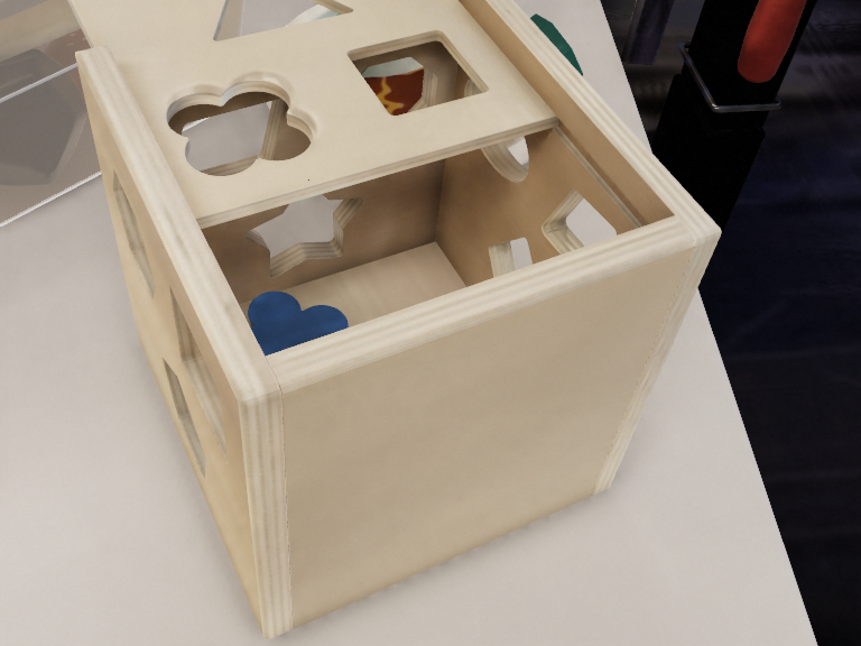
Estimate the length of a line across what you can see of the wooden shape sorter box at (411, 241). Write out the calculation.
True span ≈ 18.7 cm
Edge pixels: (318, 19), (529, 523)
Span in the image = sqrt((529 - 318)^2 + (523 - 19)^2) = 546 px
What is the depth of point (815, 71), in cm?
184.0
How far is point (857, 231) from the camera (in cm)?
158.6
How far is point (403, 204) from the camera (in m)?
0.414
